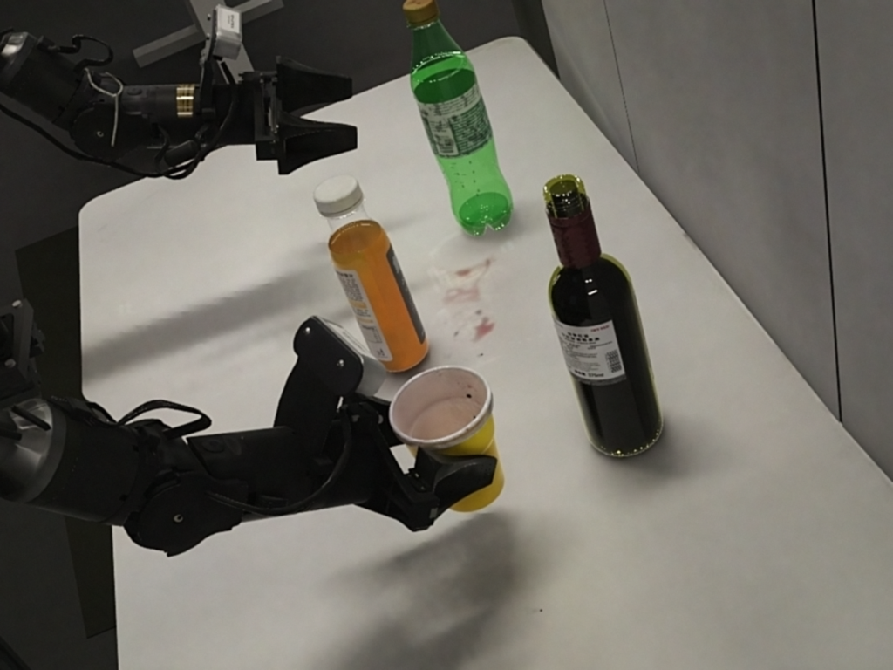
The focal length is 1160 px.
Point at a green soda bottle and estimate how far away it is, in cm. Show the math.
Position in the image: (476, 177)
Edges: (426, 135), (488, 115)
Apparent size = √((488 - 426)² + (135 - 115)²) = 65 px
Actual size ≈ 6.1 cm
Depth = focal length · actual size / apparent size = 1160 · 6.1 / 65 = 108.9 cm
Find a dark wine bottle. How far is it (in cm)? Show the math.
Position in the image: (595, 281)
Edges: (553, 325), (637, 304)
Apparent size = √((637 - 553)² + (325 - 304)²) = 87 px
Actual size ≈ 6.0 cm
Depth = focal length · actual size / apparent size = 1160 · 6.0 / 87 = 80.0 cm
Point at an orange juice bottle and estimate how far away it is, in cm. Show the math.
Position in the image: (398, 322)
Edges: (346, 297), (402, 274)
Apparent size = √((402 - 346)² + (297 - 274)²) = 61 px
Actual size ≈ 5.3 cm
Depth = focal length · actual size / apparent size = 1160 · 5.3 / 61 = 100.8 cm
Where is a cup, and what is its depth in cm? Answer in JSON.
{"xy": [428, 404], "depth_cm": 83.7}
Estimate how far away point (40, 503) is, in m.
0.63
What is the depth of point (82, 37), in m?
1.03
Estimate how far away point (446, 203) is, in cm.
123.2
